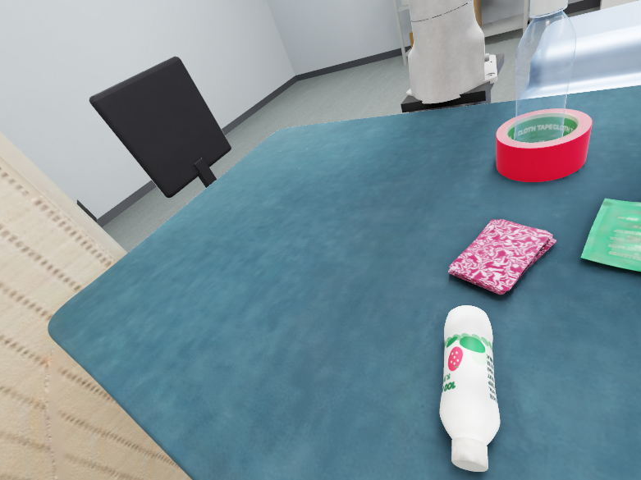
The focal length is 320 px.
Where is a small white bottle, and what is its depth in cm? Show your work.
Location: (469, 358)
Endpoints: (469, 306), (469, 437)
Size in pixels = 437 - 306 = 131 px
Real size ~ 9.8 cm
Distance = focal length * real size / size in pixels = 320 * 9.8 / 131 = 23.9 cm
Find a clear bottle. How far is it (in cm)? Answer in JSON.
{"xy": [547, 42], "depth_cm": 31.7}
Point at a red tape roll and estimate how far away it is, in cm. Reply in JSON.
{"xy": [521, 165], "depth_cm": 39.0}
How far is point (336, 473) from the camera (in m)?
0.24
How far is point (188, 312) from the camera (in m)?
0.44
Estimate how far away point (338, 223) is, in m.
0.47
